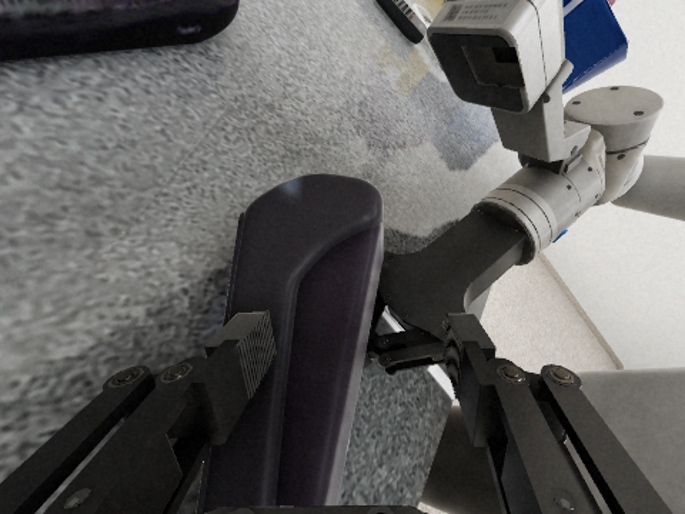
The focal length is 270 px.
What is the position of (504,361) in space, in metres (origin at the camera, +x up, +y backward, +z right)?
(-0.024, -0.055, 0.038)

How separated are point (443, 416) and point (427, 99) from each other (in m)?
0.43

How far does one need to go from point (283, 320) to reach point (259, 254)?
0.092 feet

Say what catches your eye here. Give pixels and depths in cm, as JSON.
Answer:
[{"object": "black remote control", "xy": [413, 33], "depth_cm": 42.3}]

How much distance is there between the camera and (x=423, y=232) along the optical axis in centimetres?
27.5

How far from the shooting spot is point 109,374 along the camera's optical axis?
0.13 m

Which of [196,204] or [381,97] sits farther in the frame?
[381,97]

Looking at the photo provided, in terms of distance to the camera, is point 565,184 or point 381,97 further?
point 381,97

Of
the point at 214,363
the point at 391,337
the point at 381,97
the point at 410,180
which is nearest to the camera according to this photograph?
the point at 214,363

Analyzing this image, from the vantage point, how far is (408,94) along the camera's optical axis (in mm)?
372

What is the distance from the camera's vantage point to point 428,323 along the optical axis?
5.70 inches

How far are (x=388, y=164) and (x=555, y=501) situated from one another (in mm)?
288

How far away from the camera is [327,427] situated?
0.295ft

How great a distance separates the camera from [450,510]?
313 mm

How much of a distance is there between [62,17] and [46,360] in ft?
0.51

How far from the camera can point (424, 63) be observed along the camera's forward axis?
0.45 metres

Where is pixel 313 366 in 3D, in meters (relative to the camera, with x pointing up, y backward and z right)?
(-0.038, -0.097, -0.008)

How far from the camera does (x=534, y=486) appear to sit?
0.03 metres
